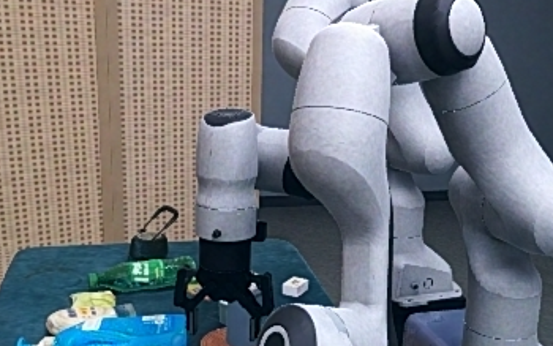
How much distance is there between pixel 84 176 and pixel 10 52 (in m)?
0.413

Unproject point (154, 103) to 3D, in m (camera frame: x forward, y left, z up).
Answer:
(2.325, 0.377, 0.214)

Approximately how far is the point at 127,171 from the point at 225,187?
138.0cm

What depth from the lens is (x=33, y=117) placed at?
7.044 ft

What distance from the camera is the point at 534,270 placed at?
107.2cm

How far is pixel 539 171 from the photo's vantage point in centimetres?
96.4

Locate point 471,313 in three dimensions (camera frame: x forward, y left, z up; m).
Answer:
(1.077, -0.295, -0.212)

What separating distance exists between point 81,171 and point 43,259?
0.484 meters

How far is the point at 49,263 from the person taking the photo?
1.803m

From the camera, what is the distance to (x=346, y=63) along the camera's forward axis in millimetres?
793

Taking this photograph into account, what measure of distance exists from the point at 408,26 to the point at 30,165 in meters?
1.593

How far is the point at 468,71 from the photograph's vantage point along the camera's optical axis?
3.034ft

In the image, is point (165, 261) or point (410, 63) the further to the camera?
point (165, 261)

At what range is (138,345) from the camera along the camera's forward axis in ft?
4.041

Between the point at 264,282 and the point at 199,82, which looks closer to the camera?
the point at 264,282

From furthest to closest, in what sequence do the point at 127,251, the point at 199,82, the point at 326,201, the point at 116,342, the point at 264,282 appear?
1. the point at 199,82
2. the point at 127,251
3. the point at 116,342
4. the point at 264,282
5. the point at 326,201

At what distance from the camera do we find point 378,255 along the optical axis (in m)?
0.846
